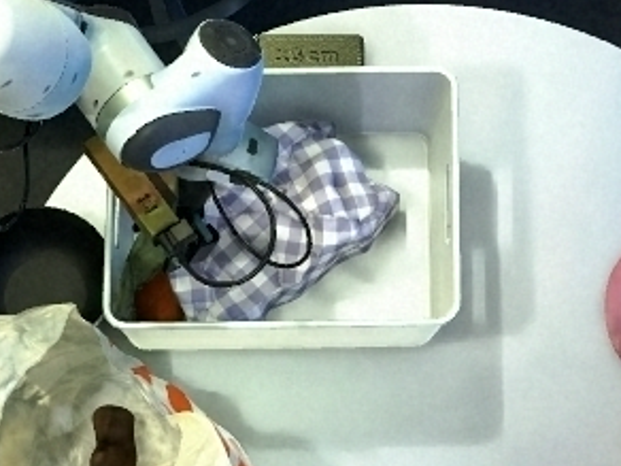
Which lies at a shorter distance from the camera: the point at column 237, row 222 or the point at column 35, row 139?
The point at column 237, row 222.
Give the depth of the point at column 171, row 3 relative to the camera.
3.81 m.
Work out how far the point at column 260, row 392 is from the camera's viewpoint.
3.03 m.
